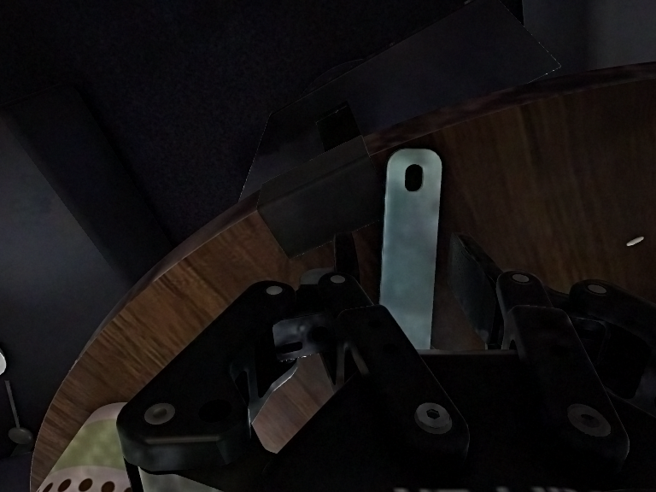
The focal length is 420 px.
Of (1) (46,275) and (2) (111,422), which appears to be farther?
(1) (46,275)

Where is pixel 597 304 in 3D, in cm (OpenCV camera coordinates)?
(7.1, 1.5, 11.3)

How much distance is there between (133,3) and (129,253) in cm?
63.6

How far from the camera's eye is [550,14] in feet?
3.037

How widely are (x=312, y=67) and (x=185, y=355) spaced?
117.6 cm

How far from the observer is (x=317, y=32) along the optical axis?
110.6cm

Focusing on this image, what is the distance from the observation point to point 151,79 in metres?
1.146

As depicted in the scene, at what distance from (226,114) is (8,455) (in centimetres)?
130.2

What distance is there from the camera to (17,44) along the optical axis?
42.77 inches

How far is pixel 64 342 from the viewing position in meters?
1.138

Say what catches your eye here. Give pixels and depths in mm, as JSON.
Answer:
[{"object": "teal utensil", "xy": [418, 231], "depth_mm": 168}]

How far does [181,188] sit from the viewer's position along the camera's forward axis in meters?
1.315

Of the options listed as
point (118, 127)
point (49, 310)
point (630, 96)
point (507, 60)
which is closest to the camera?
point (630, 96)

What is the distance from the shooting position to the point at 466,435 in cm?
6.8

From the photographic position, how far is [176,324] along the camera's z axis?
0.207m

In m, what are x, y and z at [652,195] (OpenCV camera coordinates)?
(0.134, -0.021, 0.180)

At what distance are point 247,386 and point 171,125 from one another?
1255mm

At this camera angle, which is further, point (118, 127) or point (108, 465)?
point (118, 127)
